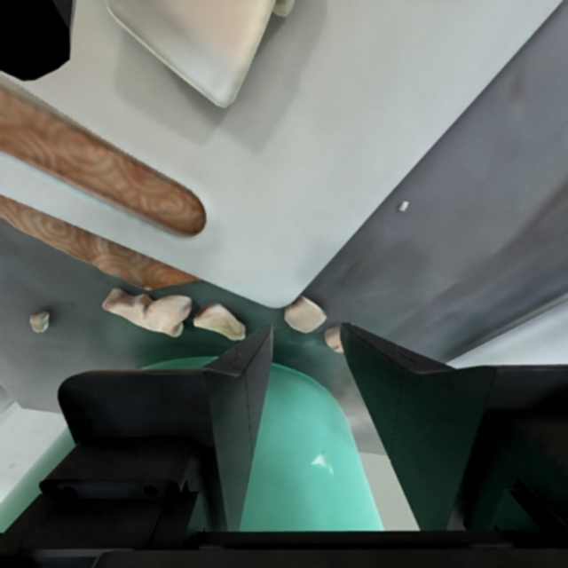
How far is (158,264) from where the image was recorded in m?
0.109

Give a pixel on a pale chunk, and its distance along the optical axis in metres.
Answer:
(311, 314), 0.124 metres

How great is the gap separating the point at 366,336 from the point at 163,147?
0.109m

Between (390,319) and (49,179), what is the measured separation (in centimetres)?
20.0

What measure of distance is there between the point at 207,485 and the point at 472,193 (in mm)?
144

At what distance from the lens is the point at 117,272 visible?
0.368ft

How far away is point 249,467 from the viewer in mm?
64

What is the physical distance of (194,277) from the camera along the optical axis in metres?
0.115

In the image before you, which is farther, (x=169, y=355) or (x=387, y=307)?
(x=169, y=355)

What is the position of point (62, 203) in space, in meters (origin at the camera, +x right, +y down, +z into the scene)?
(-0.096, -0.035, 0.084)

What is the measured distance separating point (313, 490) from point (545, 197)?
18.3 centimetres

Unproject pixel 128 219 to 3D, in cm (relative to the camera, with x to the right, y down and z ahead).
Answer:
(-7.2, -3.0, 8.9)

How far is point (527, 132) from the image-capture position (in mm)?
76

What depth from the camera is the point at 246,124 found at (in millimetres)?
68

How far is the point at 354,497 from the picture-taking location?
11.3cm

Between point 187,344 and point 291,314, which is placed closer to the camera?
point 291,314

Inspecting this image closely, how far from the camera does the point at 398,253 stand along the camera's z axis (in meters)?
0.110

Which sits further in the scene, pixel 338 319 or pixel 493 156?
pixel 338 319
